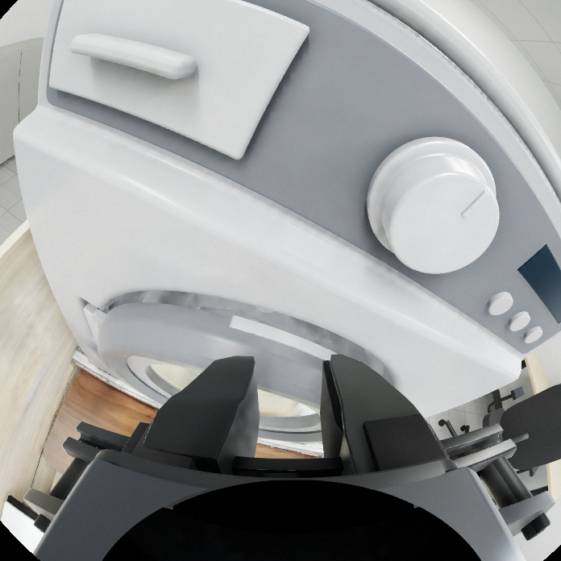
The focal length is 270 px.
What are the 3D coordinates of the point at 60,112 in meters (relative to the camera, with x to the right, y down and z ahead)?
(-0.103, -0.075, 0.074)

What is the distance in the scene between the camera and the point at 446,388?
0.15 metres

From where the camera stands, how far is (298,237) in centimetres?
9.9

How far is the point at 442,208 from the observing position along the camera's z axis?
62mm

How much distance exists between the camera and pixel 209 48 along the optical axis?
0.173ft

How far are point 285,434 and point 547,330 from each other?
26.0cm

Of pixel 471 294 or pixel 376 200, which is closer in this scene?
pixel 376 200

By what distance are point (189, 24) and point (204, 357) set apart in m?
0.13

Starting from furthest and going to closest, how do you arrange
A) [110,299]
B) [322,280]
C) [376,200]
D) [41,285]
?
1. [41,285]
2. [110,299]
3. [322,280]
4. [376,200]

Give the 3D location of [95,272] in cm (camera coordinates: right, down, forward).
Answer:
(-10.4, -0.3, 12.4)

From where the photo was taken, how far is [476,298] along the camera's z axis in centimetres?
10.7

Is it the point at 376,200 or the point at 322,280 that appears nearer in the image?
the point at 376,200

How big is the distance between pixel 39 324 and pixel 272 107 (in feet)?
0.94

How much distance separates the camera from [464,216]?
61mm

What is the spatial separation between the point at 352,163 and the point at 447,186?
31 mm

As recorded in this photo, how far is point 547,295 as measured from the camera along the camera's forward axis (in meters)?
0.09

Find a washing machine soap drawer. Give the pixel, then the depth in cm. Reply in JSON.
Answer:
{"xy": [155, 59], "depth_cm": 4.7}

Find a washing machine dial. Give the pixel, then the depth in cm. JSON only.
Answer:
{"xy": [431, 218], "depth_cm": 6.6}

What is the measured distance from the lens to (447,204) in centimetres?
6.1
